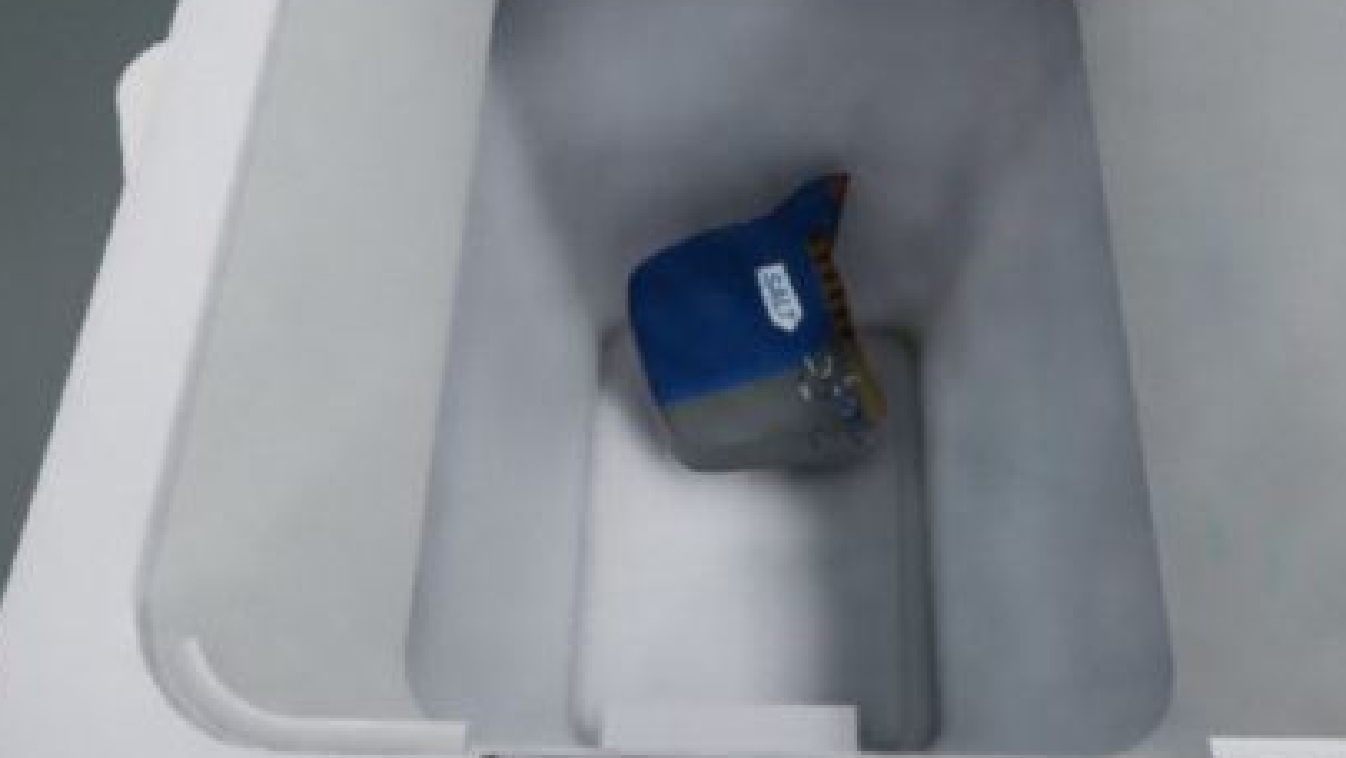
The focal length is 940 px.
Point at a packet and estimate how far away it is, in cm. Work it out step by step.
Pixel: (812, 397)
Endpoints: (638, 349), (850, 316)
Apparent span = sqrt((850 - 638)^2 + (349 - 316)^2) = 215 px
Actual span: about 8.7 cm
Depth = focal length * actual span / apparent span = 940 * 8.7 / 215 = 38.0 cm
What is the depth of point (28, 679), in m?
0.099
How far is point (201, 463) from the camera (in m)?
0.115
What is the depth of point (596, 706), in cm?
41.0
